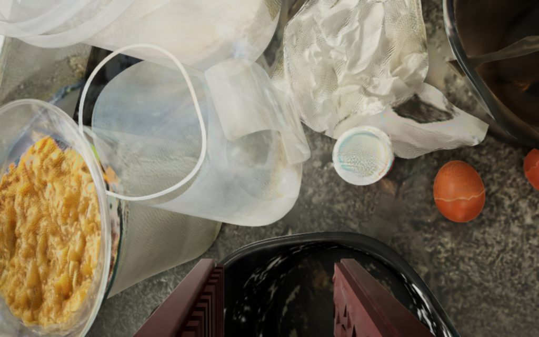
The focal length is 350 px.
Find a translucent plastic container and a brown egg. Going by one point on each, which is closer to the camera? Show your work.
Translucent plastic container: at (239, 141), depth ≈ 26.2 cm
Brown egg: at (462, 177), depth ≈ 31.6 cm
Comparison: 26.2 < 31.6
Closer: translucent plastic container
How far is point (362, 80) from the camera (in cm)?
35.8
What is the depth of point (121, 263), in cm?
30.2
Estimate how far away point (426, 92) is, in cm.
34.1
